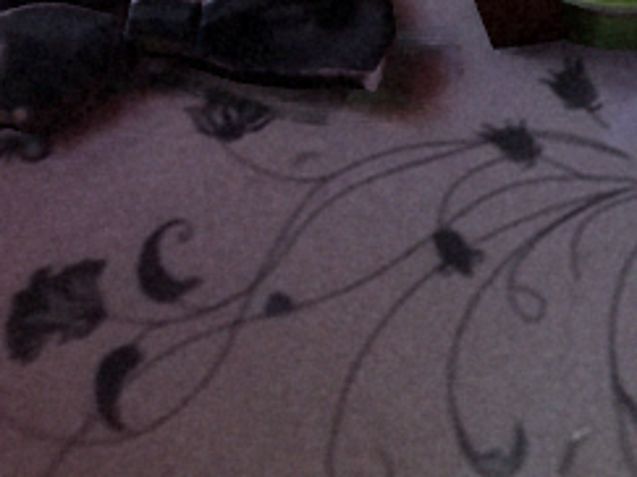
closest to cam between pixel (242, 365) and pixel (444, 27)? -> pixel (242, 365)
Measure the bow seen at (292, 24) to pixel (242, 365), straight line. Report lengths in mm. -> 114 millimetres
which of pixel (507, 381) and the bow seen at (292, 24) does the camera see from farther away -> the bow seen at (292, 24)
Length of the straight line joining pixel (507, 381) and pixel (127, 279)? Report lengths in mm. -> 109 millimetres
Give me the range from the camera to pixel (127, 279). Report lengths in mm. -> 419 millimetres
distance camera pixel (179, 226)
Report lengths in mm. -> 428 millimetres
